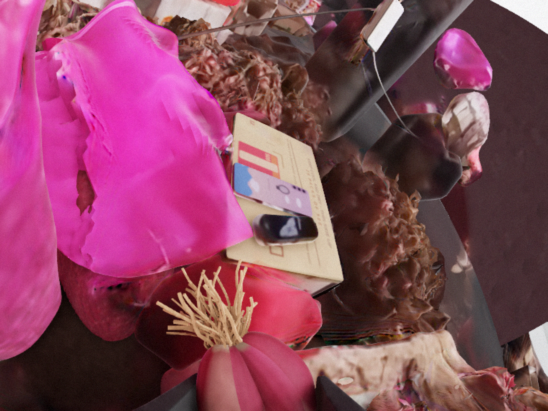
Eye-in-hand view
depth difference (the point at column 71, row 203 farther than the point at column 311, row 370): 6.9 cm
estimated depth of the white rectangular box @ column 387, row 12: 55.7 cm
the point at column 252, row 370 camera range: 6.8 cm
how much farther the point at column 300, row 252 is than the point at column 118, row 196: 12.2 cm
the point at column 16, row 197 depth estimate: 9.2 cm
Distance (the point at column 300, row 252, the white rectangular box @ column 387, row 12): 70.1 cm
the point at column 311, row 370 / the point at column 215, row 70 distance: 69.0 cm
